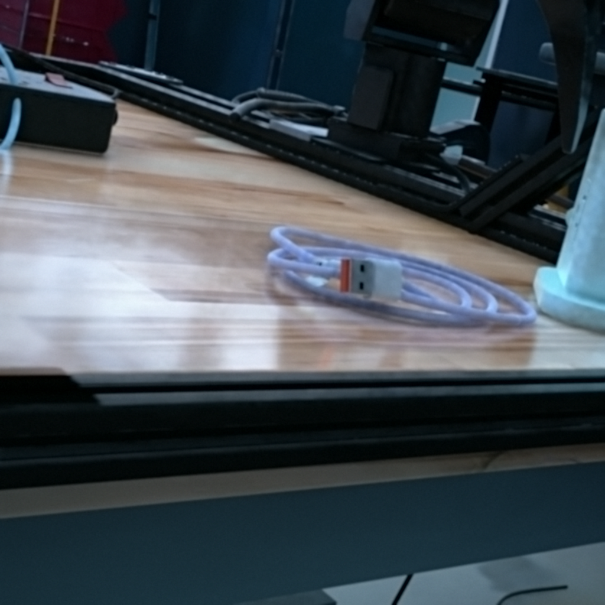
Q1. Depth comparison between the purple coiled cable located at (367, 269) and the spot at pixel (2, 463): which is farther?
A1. purple coiled cable located at (367, 269)

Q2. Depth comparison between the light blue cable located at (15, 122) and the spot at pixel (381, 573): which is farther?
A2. light blue cable located at (15, 122)

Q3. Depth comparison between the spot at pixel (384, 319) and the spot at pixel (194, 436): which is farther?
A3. spot at pixel (384, 319)

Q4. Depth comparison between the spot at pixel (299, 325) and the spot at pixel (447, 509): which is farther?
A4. spot at pixel (447, 509)

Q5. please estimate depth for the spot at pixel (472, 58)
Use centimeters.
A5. 77.5

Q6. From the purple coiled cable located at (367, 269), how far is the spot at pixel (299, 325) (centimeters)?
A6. 3.8

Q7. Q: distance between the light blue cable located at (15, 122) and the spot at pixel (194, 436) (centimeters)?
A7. 35.6

